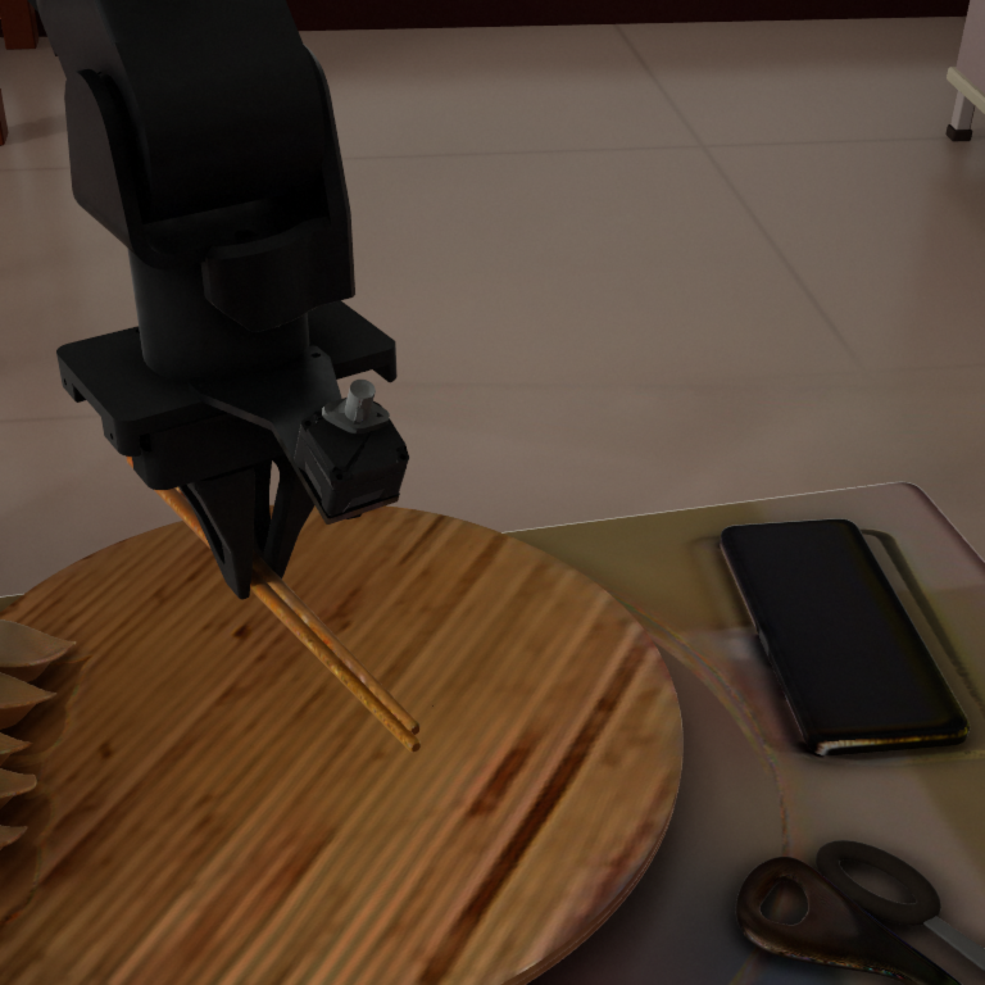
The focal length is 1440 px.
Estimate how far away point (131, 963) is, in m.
0.532
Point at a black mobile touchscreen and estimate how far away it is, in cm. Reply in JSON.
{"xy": [835, 691], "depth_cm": 67.8}
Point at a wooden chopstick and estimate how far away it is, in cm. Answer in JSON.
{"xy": [402, 735], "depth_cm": 46.0}
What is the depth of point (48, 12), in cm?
46.5
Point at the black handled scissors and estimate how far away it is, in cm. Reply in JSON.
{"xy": [829, 927], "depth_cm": 57.1}
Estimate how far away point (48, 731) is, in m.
0.637
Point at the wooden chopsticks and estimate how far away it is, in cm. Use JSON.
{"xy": [361, 670], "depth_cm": 48.7}
